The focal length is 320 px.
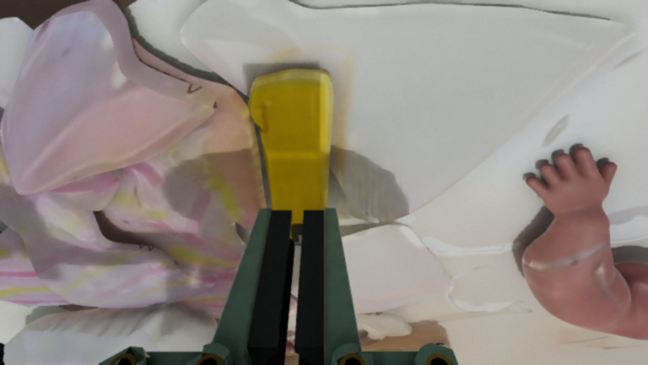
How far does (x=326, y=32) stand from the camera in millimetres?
115

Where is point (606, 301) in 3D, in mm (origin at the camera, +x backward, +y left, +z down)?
(-168, -149, 63)

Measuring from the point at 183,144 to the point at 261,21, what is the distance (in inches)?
2.41

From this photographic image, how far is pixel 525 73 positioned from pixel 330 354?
4.49 inches

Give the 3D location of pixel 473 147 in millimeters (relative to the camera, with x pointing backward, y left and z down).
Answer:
(-121, -57, -13)

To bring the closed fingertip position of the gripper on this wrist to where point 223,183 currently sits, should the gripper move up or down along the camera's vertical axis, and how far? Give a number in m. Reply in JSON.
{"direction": "up", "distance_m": 0.019}

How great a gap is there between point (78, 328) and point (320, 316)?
22.0cm

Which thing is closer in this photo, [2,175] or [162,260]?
[2,175]

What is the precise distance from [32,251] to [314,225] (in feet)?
0.531

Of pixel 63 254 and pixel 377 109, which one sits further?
pixel 63 254

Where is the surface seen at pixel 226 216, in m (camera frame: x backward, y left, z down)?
(-0.173, 0.053, 0.019)

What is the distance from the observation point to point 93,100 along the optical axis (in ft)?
0.373

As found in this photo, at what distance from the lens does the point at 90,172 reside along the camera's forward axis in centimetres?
12.1

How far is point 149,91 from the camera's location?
116mm

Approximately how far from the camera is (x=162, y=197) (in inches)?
6.09

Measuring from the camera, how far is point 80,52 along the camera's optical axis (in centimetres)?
10.8

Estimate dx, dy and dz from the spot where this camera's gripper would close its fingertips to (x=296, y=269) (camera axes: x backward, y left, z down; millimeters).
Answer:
(-66, 7, 32)

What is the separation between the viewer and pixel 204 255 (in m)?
0.191

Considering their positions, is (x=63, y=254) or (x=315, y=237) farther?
(x=63, y=254)

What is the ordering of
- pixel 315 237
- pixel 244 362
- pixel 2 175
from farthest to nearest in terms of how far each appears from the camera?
pixel 2 175
pixel 315 237
pixel 244 362

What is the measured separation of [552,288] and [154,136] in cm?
20.7

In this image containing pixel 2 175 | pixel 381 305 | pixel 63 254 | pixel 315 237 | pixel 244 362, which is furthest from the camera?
pixel 381 305

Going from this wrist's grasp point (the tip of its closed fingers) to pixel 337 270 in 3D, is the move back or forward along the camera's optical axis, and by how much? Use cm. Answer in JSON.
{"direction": "back", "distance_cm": 2.7}

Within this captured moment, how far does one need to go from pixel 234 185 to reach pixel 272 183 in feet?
0.070

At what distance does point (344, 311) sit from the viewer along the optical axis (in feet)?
0.284

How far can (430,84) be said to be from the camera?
4.64 inches

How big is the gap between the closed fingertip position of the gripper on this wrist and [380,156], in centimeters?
4.6
